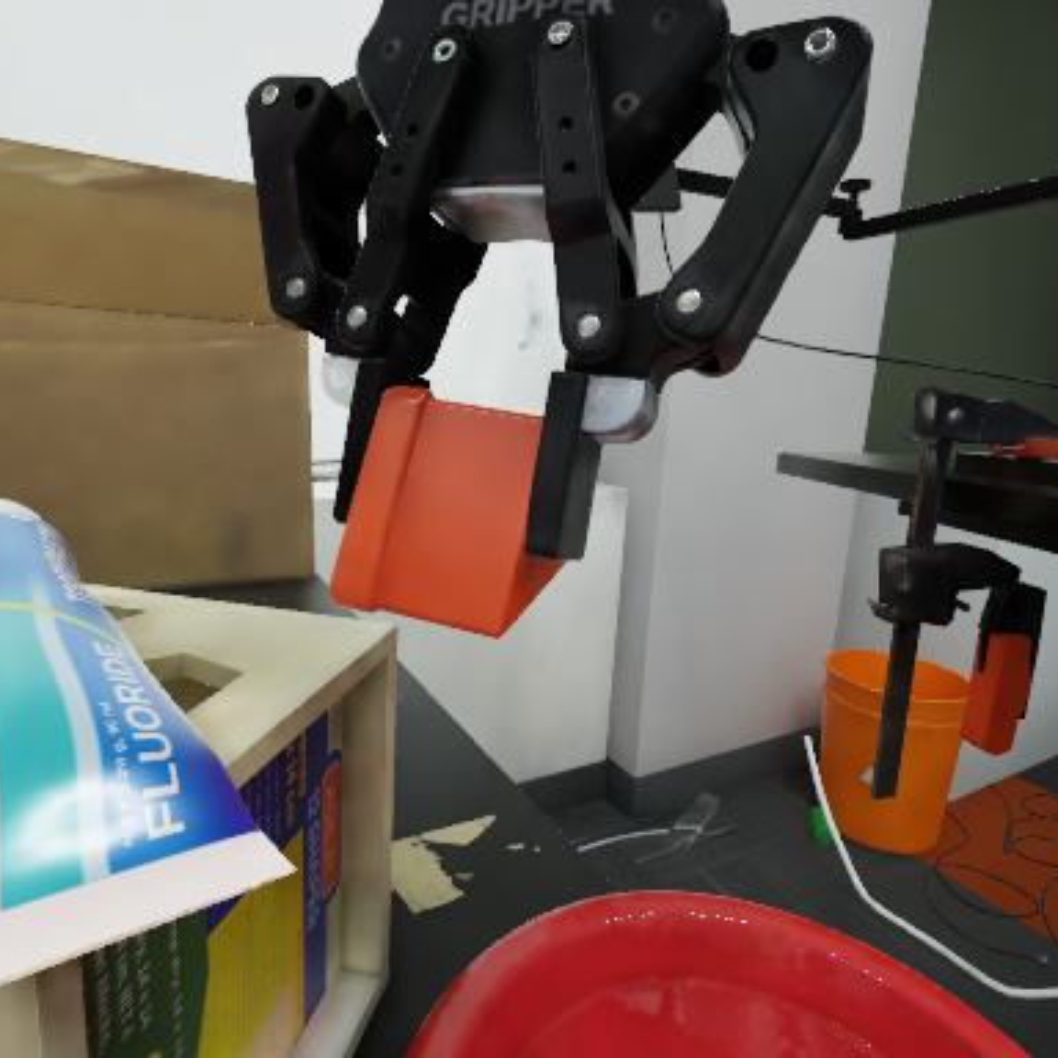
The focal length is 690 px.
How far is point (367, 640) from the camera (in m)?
0.213
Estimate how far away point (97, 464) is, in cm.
64.9
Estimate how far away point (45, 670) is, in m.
0.123
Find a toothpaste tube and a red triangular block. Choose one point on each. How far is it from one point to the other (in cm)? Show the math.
Toothpaste tube: at (92, 750), depth ~ 11.0 cm
Red triangular block: at (467, 527), depth ~ 14.0 cm
Gap in the image plane ~ 6.8 cm
Depth gap = 14.0 - 11.0 = 3.0 cm
Total distance = sqrt(gap in the image plane**2 + depth gap**2) = sqrt(6.8**2 + 3.0**2) = 7.4 cm
